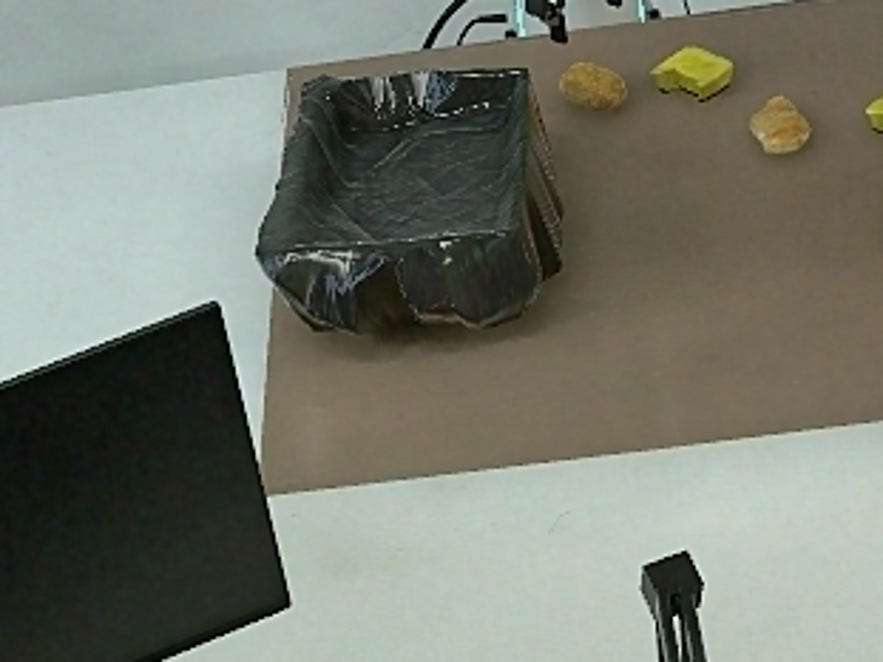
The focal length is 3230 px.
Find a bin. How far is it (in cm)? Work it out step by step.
Position in the image: (441, 197)
Edges: (270, 208), (559, 193)
Apparent size = sqrt((559 - 270)^2 + (208 - 193)^2) = 289 px
True size ≈ 30.5 cm
Distance from the camera = focal length * true size / apparent size = 3230 * 30.5 / 289 = 340.9 cm
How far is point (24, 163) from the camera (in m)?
3.692
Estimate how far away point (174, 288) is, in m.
3.448
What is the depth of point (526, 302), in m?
3.283
